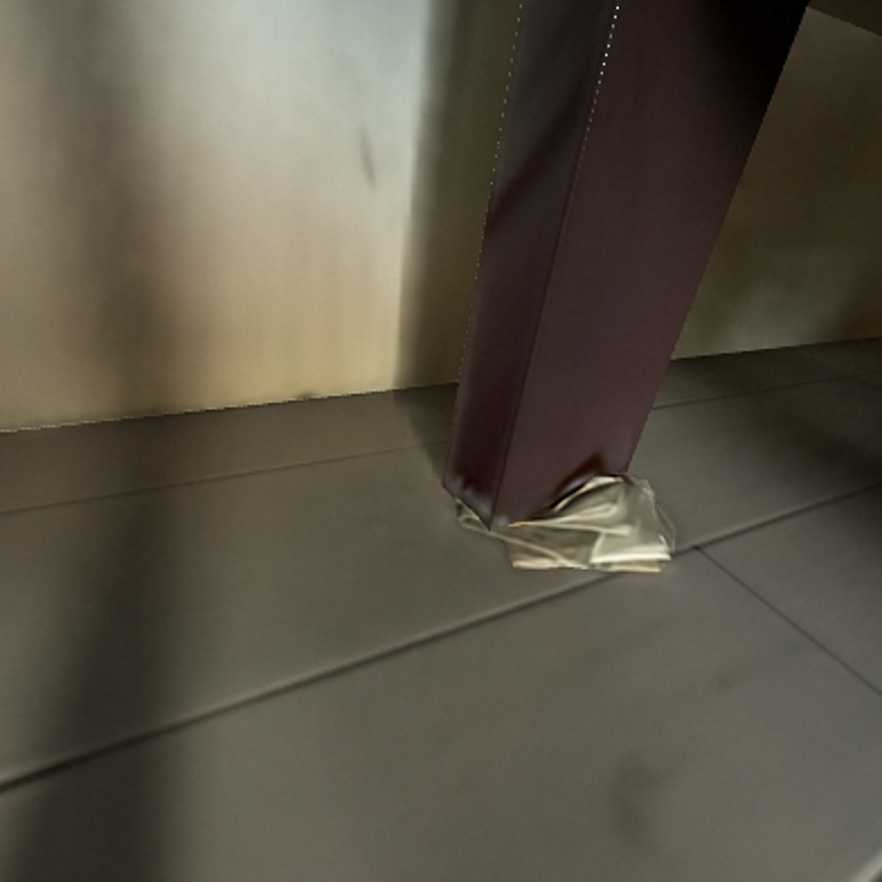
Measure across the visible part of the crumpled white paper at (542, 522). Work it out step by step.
Actual size: about 13.4 cm
Opposite edges: (459, 522), (672, 522)
Size in pixels = 672 - 459 = 213 px
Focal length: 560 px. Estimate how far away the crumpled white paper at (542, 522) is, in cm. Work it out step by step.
Distance = focal length * actual size / size in pixels = 560 * 13.4 / 213 = 35.2 cm
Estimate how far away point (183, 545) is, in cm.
28.5
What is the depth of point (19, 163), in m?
0.28
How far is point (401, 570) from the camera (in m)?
0.29
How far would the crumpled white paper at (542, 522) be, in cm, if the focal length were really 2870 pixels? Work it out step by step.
Distance = focal length * actual size / size in pixels = 2870 * 13.4 / 213 = 180.6 cm
